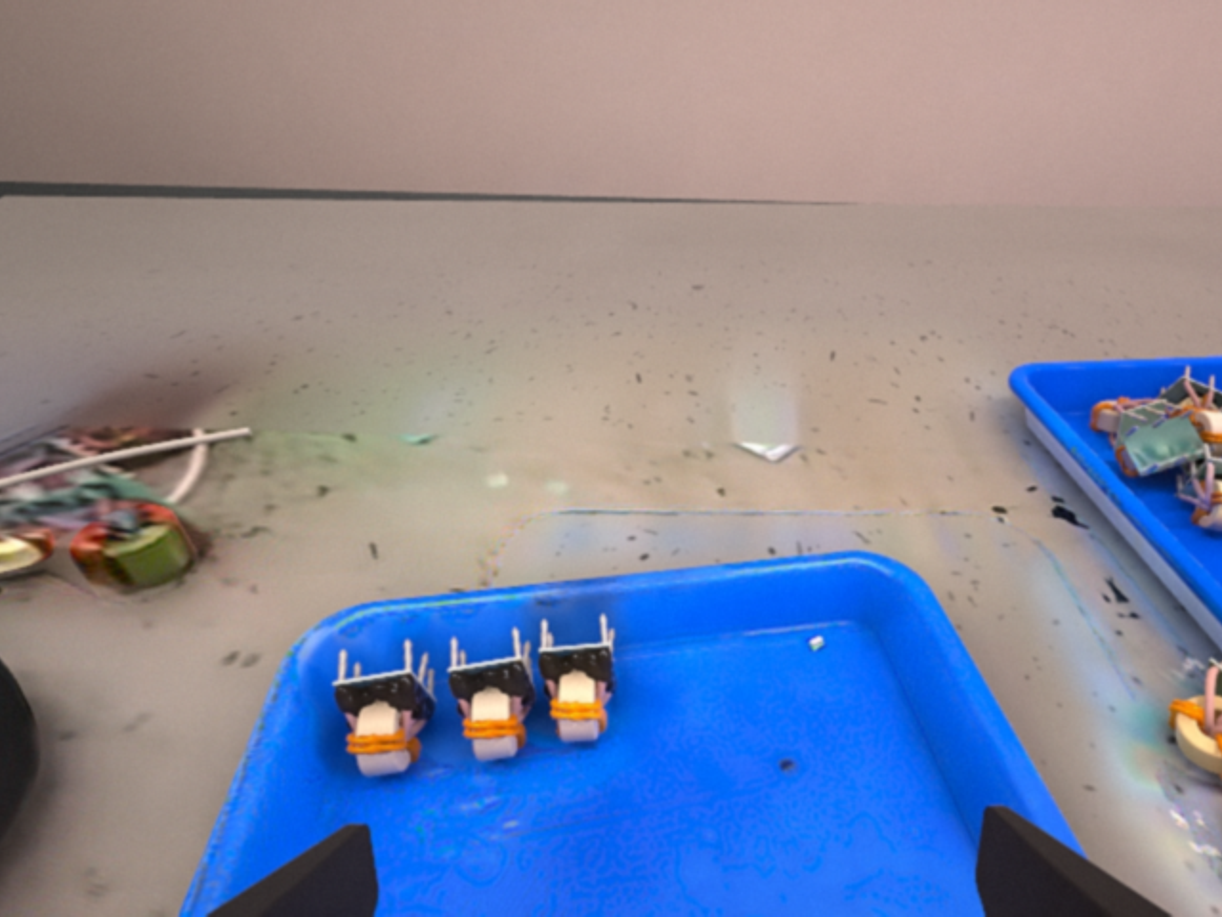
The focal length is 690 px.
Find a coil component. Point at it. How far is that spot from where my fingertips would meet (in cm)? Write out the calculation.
Where the fingertips would meet: at (676, 848), depth ≈ 10.1 cm
Coil component: at (573, 673), depth ≈ 24.9 cm
Forward = object depth - fingertip depth = 24.9 - 10.1 = 14.8 cm
Right of the fingertips ≈ -4.2 cm
Down from the fingertips ≈ 2.1 cm
Distance = √(forward² + right² + down²) = √(14.8² + (-4.2)² + 2.1²) = 15.5 cm
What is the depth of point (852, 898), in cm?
21.3
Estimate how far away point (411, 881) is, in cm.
21.5
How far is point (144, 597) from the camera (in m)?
0.310
